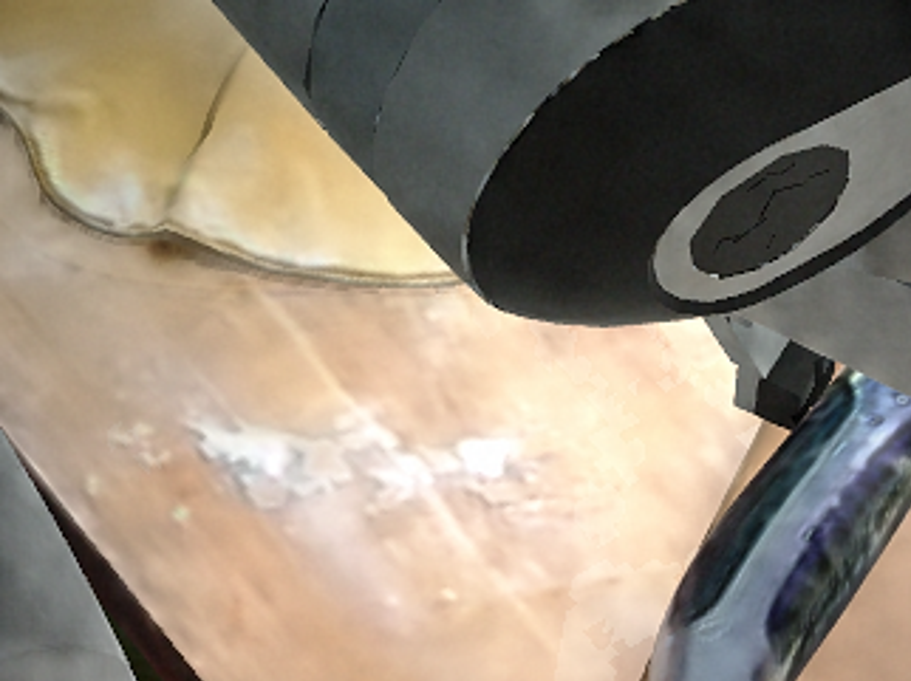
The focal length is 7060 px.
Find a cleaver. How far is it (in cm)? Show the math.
Position in the image: (745, 620)
Endpoints: (701, 547), (843, 614)
Size in pixels = sqrt((843 - 701)^2 + (614 - 547)^2) = 157 px
Real size: about 3.1 cm
Depth = focal length * real size / size in pixels = 7060 * 3.1 / 157 = 139.4 cm
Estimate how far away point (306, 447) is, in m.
1.524
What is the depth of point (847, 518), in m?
1.412
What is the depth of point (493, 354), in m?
1.542
